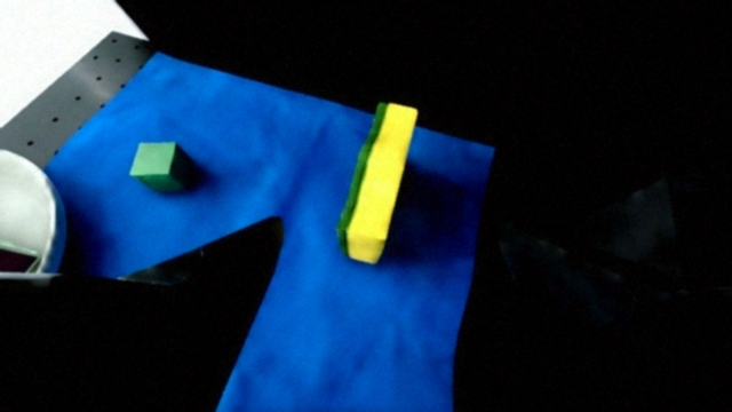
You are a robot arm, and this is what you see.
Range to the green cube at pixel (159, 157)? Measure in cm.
The depth of the green cube at pixel (159, 157) is 22 cm.
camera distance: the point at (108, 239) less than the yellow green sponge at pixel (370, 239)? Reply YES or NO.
NO
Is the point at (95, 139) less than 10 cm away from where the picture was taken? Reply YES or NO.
NO
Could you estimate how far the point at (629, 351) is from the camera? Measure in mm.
Looking through the camera, the point at (629, 351) is about 62 mm away.
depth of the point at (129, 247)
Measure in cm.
In camera coordinates, the point at (129, 247) has a depth of 22 cm.
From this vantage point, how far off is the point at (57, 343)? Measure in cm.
In this image, the depth of the point at (57, 343) is roughly 4 cm.
